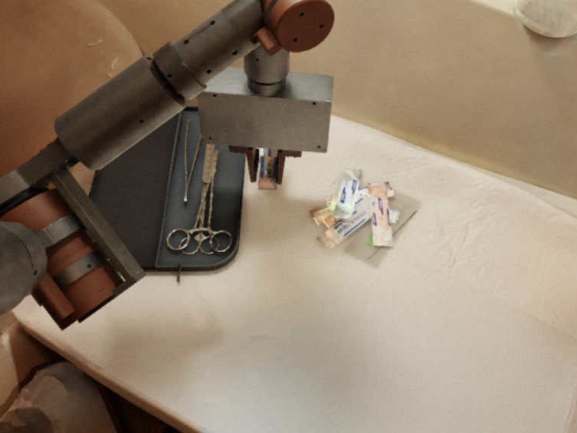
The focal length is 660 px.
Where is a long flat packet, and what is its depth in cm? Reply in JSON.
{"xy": [343, 201], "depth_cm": 85.4}
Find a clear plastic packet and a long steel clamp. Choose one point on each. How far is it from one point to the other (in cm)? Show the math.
Clear plastic packet: at (370, 254), depth ≈ 81.1 cm
Long steel clamp: at (214, 159), depth ≈ 87.6 cm
Offset across the image ≈ 23.8 cm
Depth offset = 87.6 − 81.1 = 6.5 cm
Distance = √(offset across the image² + depth offset²) = √(23.8² + 6.5²) = 24.7 cm
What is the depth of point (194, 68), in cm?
57.3
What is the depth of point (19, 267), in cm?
48.9
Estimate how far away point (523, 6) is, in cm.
71.2
